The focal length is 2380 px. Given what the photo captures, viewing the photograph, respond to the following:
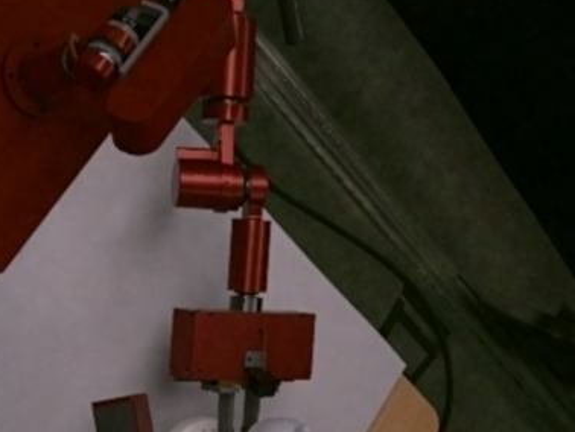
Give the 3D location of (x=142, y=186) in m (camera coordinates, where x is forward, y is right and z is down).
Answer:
(2.677, -0.164, -0.033)

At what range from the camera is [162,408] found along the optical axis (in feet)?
8.663

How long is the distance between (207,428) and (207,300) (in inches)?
6.67

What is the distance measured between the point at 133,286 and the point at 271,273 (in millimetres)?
201

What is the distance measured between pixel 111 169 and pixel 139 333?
0.186 m

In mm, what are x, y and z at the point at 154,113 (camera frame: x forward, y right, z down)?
(1822, -102, -79)

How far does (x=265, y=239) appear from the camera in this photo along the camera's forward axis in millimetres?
2551

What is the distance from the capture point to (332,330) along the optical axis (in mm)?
2818

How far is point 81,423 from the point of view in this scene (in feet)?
8.426

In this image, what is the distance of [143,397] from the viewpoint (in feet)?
7.805

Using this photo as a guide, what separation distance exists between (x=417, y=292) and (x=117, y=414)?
144.2 cm

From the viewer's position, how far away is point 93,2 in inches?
80.12

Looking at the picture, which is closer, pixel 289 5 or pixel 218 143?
pixel 289 5

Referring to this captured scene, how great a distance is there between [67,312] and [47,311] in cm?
2.6

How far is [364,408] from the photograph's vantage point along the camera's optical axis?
282.8cm

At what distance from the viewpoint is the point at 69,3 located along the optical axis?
2.018 metres

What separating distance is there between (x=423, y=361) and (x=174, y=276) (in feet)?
3.602

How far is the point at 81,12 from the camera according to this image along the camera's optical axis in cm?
202.5

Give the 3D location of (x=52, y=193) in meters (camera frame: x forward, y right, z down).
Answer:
(1.973, -0.195, -0.018)
